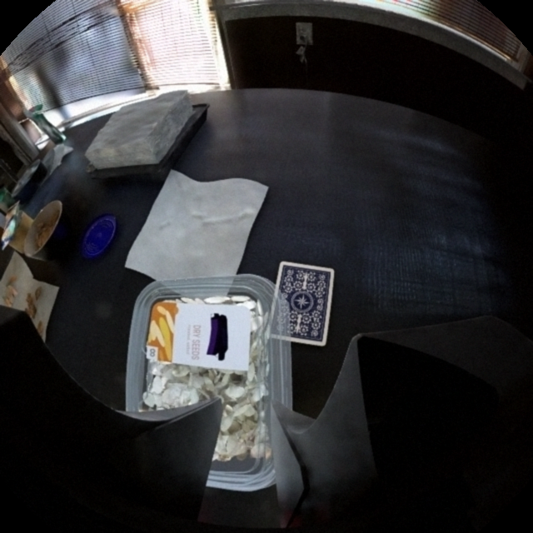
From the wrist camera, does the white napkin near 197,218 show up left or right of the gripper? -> left
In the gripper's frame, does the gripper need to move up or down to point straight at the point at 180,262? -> up
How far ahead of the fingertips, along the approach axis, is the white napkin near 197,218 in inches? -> 9.1
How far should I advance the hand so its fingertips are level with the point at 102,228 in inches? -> 9.7
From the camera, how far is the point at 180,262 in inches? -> 11.1
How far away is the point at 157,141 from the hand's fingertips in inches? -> 15.3
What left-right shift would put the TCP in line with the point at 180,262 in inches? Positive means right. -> -3.9
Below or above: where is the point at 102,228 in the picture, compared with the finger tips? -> above
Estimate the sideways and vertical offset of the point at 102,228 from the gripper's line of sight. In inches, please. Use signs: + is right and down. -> -10.4, -2.6
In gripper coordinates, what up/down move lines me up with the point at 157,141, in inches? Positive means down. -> -7.9
